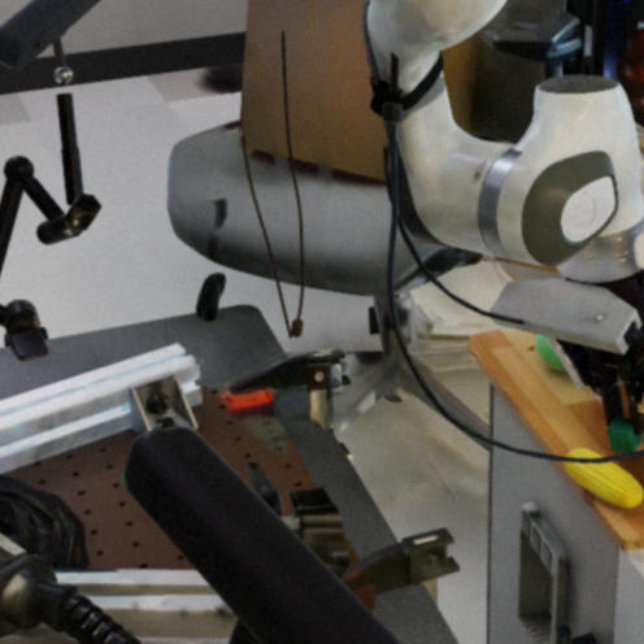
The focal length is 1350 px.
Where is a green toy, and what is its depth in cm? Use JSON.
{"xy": [621, 434], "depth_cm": 128.5}
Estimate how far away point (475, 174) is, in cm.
111.8
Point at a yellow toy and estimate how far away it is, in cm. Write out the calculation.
Pixel: (608, 484)
Endpoints: (594, 494), (615, 464)
Apparent size = sqrt((615 - 594)^2 + (494 - 464)^2) = 37 px
Physical size: about 3.4 cm
Depth = focal length * physical size / apparent size = 1350 * 3.4 / 37 = 124.1 cm
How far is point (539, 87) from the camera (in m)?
1.15
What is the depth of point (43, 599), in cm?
80.3
